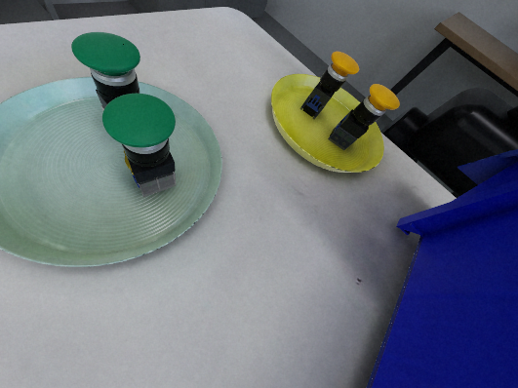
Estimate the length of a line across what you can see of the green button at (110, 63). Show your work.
Actual size ≈ 3.7 cm
Edge pixels: (90, 74), (137, 49)
Size in the image = sqrt((137 - 90)^2 + (74 - 49)^2) = 53 px
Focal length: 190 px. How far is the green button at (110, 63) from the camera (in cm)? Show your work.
Depth = focal length * actual size / size in the image = 190 * 3.7 / 53 = 13.3 cm
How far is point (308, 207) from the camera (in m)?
0.222
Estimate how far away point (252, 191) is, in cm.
20.9
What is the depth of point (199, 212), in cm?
16.8
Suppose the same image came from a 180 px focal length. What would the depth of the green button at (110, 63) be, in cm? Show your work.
Depth = focal length * actual size / size in the image = 180 * 3.7 / 53 = 12.6 cm
